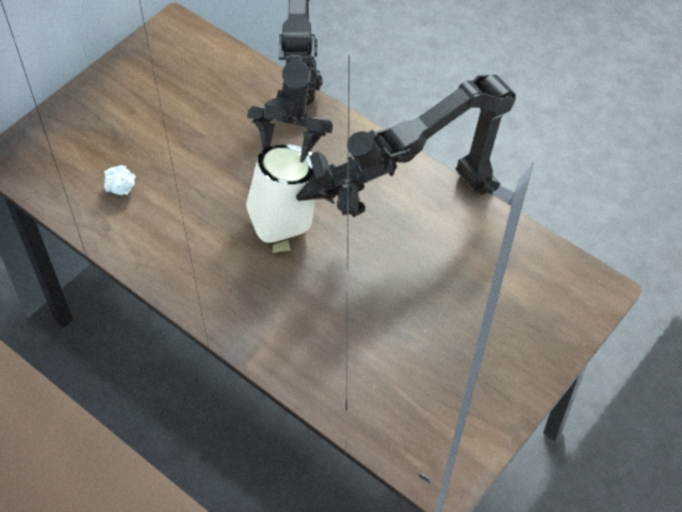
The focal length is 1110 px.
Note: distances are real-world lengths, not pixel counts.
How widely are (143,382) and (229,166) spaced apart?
820 millimetres

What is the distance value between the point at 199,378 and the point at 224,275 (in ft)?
2.51

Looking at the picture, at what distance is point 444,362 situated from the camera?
236.8cm

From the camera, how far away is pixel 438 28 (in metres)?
3.98

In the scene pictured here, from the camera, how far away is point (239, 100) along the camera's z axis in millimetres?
2792

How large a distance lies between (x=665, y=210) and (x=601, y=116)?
0.42m

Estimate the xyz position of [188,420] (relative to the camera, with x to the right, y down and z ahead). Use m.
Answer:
(-0.429, 0.461, 3.105)

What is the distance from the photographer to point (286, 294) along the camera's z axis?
2.46 meters

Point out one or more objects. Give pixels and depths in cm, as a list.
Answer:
- crumpled paper [116,175]: 257.1 cm
- white bin [293,217]: 244.9 cm

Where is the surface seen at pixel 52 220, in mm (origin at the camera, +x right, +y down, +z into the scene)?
(-672, -83, 2581)

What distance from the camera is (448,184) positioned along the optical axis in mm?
2641

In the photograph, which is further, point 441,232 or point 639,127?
point 639,127

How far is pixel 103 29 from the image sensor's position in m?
2.84

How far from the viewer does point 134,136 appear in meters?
2.73

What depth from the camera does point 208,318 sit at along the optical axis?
95.67 inches

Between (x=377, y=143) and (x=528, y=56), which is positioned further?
(x=528, y=56)

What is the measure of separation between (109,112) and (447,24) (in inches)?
64.13

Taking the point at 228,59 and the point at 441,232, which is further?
the point at 228,59
